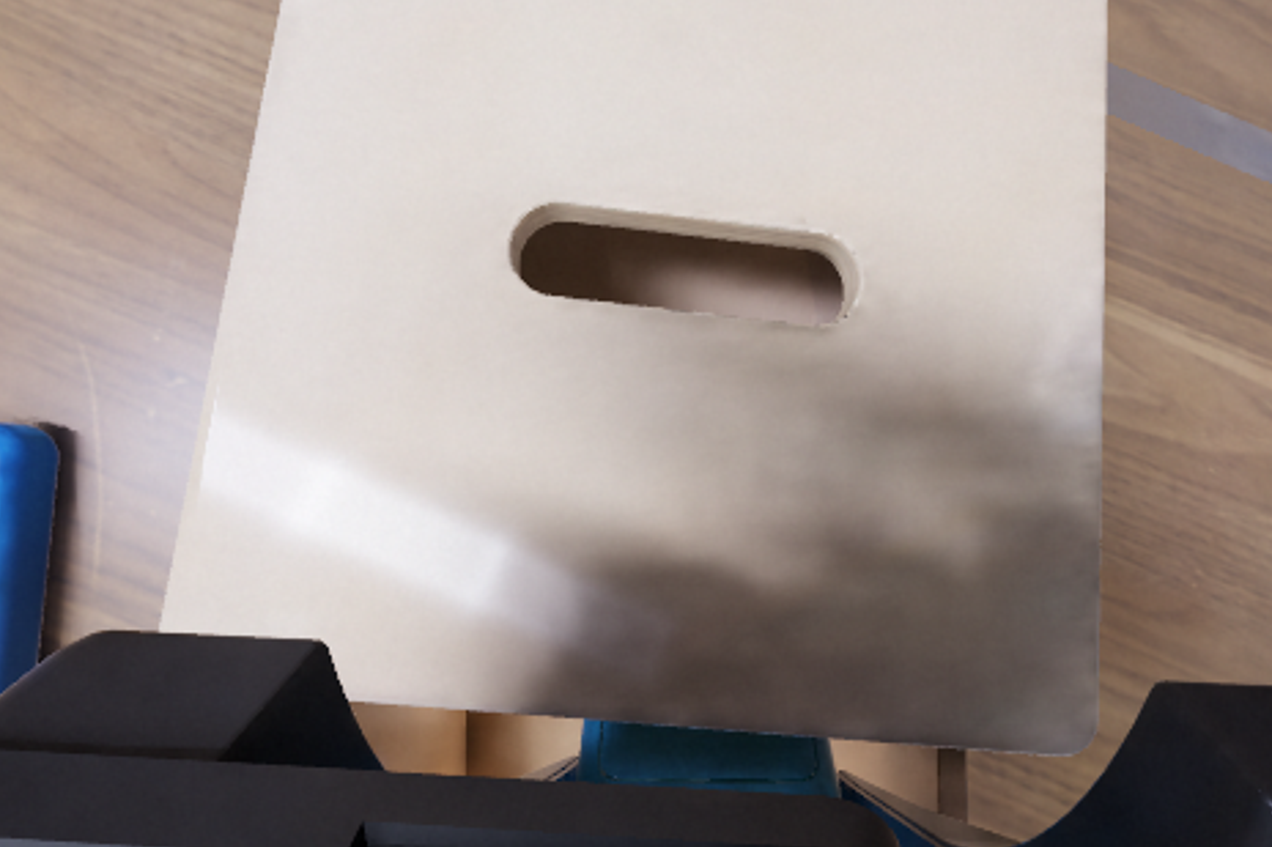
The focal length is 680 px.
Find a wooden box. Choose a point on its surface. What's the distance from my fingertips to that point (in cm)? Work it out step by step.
Where the fingertips would meet: pixel (701, 781), depth ≈ 14.4 cm
Wooden box: pixel (514, 354), depth ≈ 11.2 cm
Ahead = object depth − fingertip depth = 11.2 − 14.4 = -3.2 cm
Right of the fingertips ≈ -3.2 cm
Down from the fingertips ≈ -8.9 cm
Total distance = √(ahead² + right² + down²) = √((-3.2)² + (-3.2)² + (-8.9)²) = 10.0 cm
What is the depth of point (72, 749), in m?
0.041
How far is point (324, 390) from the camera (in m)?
0.110
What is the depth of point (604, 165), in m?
0.118
